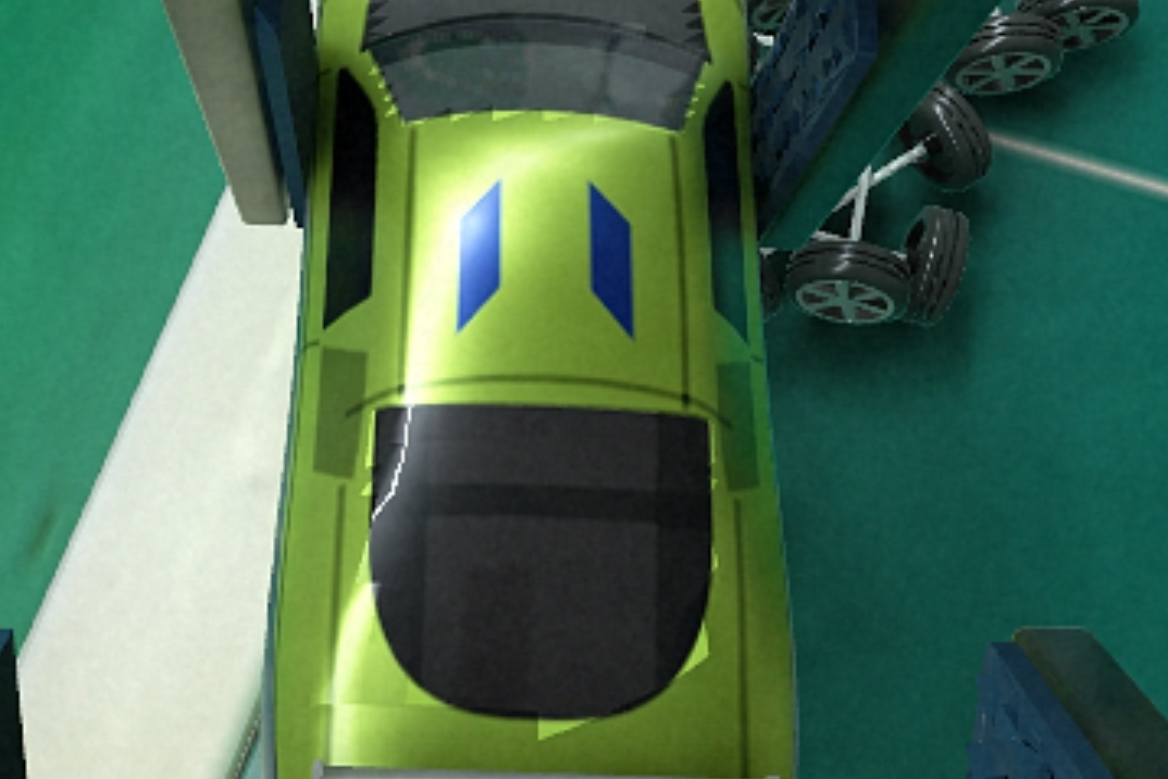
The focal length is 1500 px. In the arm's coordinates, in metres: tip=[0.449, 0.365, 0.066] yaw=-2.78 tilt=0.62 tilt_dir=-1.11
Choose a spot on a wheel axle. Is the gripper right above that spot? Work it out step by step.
Wheel axle: pixel (820, 291)
Spot straight below the gripper: (503, 750)
Offset right in the image ≈ 0.052 m
Offset up in the image ≈ 0.075 m
Image right, in the arm's axes = (cos(yaw), sin(yaw)) = (cos(-2.78), sin(-2.78)) = (-0.935, -0.354)
Image up, in the arm's axes = (-sin(yaw), cos(yaw)) = (0.354, -0.935)
Move = offset right × image right + offset up × image up = 0.052 × (-0.935, -0.354) + 0.075 × (0.354, -0.935) = (-0.022, -0.089) m
New position = tip + move = (0.449, 0.365) + (-0.022, -0.089) = (0.427, 0.276) m
Distance to move = √((-0.022)² + (-0.089)²) = 0.092 m
Lined up (within 0.02 m)? 0.092 ≥ 0.02, so no
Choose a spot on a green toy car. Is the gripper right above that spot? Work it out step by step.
Green toy car: pixel (549, 206)
Spot straight below the gripper: (503, 750)
Offset right in the image ≈ 0.006 m
Offset up in the image ≈ 0.053 m
Image right, in the arm's axes = (cos(yaw), sin(yaw)) = (cos(-2.78), sin(-2.78)) = (-0.935, -0.354)
Image up, in the arm's axes = (-sin(yaw), cos(yaw)) = (0.354, -0.935)
Move = offset right × image right + offset up × image up = 0.006 × (-0.935, -0.354) + 0.053 × (0.354, -0.935) = (0.013, -0.052) m
New position = tip + move = (0.449, 0.365) + (0.013, -0.052) = (0.462, 0.313) m
Distance to move = √(0.013² + (-0.052)²) = 0.054 m
Lined up (within 0.02 m)? 0.054 ≥ 0.02, so no
